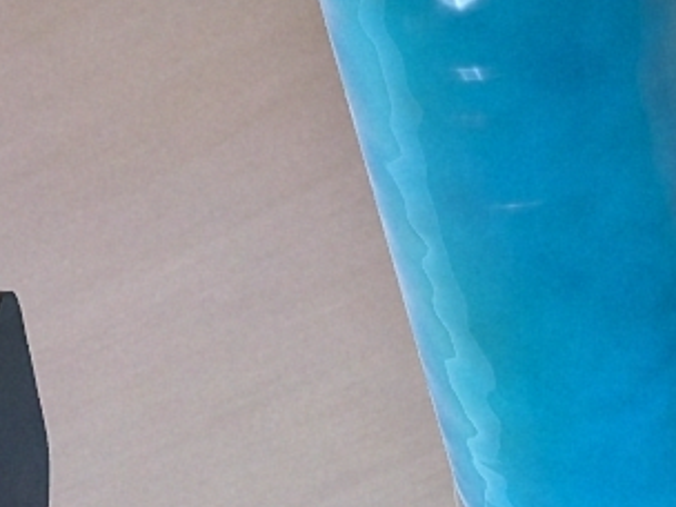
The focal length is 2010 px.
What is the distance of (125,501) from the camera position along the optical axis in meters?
0.35

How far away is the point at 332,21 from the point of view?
9.35 inches

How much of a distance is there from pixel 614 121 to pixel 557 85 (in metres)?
0.01

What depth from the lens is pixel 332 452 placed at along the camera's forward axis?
0.34 m

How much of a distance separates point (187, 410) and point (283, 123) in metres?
0.07

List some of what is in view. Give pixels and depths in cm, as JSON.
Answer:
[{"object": "blue tube", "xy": [548, 234], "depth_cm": 24.4}]

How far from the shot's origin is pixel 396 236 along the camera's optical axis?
25.9 cm

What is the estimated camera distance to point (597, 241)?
0.25 meters

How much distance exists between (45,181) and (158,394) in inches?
1.92

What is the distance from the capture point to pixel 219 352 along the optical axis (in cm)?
32.6

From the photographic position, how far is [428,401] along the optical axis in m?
0.33

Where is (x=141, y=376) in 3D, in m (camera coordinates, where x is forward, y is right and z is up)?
(0.331, -0.032, -0.020)

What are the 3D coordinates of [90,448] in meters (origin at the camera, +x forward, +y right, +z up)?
(0.344, -0.042, -0.033)

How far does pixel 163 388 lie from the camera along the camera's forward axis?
0.33 meters

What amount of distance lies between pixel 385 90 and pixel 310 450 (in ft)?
0.39
